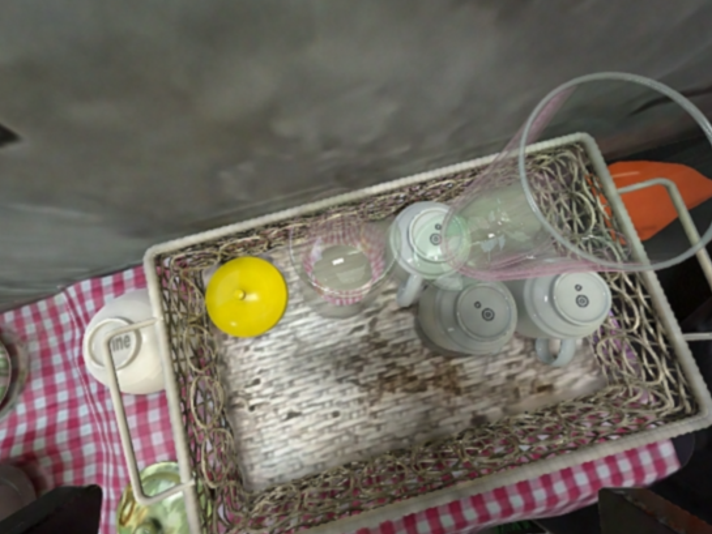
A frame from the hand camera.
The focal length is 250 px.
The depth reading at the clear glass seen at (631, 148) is 0.123 meters.
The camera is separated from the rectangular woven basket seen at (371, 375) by 0.264 meters.
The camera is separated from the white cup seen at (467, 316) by 0.227 meters.
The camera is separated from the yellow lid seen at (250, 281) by 0.251 meters.
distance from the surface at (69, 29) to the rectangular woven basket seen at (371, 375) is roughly 0.292 meters
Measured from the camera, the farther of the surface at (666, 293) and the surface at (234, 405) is the surface at (666, 293).
